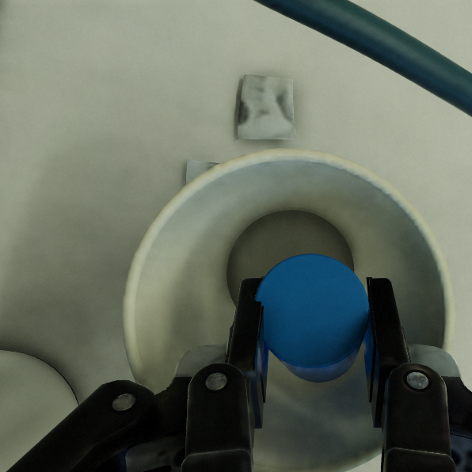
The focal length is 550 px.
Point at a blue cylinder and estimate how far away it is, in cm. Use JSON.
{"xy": [315, 324], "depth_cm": 14.1}
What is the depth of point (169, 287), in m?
0.170
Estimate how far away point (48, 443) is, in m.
0.101
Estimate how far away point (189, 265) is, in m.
0.188
